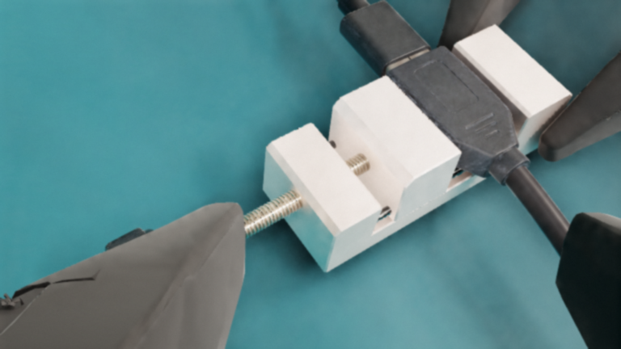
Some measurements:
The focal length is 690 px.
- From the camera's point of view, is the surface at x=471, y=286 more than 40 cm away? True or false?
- false
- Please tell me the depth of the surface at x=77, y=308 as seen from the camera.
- approximately 4.9 cm
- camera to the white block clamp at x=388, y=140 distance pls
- approximately 13.9 cm
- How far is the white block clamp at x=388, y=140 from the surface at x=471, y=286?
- approximately 3.9 cm
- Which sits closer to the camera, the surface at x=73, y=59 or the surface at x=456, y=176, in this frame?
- the surface at x=456, y=176
